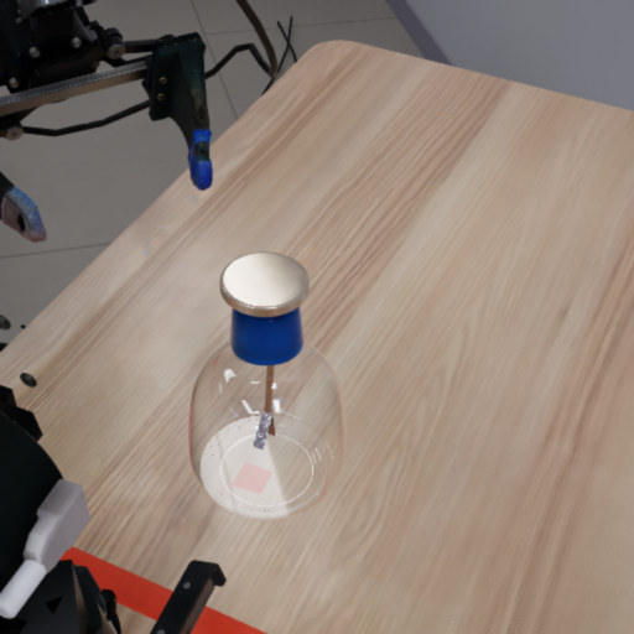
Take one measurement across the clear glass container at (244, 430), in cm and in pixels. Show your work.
Real size ≈ 9.2 cm
Edge pixels: (188, 430), (346, 430)
Size in pixels = 346 − 188 = 158 px
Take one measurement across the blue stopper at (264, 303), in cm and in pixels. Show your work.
Real size ≈ 6.1 cm
Edge pixels: (264, 251), (264, 365)
Size in pixels = 365 − 251 = 114 px
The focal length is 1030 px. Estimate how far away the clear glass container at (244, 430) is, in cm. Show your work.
Depth = focal length × real size / size in pixels = 1030 × 9.2 / 158 = 60.0 cm
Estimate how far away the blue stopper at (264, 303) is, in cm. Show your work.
Depth = focal length × real size / size in pixels = 1030 × 6.1 / 114 = 55.1 cm
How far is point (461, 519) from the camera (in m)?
0.625
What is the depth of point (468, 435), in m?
0.675
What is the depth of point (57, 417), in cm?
67.3
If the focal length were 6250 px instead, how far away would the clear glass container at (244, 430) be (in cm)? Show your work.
Depth = focal length × real size / size in pixels = 6250 × 9.2 / 158 = 363.9 cm
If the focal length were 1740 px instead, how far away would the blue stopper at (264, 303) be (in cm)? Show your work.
Depth = focal length × real size / size in pixels = 1740 × 6.1 / 114 = 93.1 cm
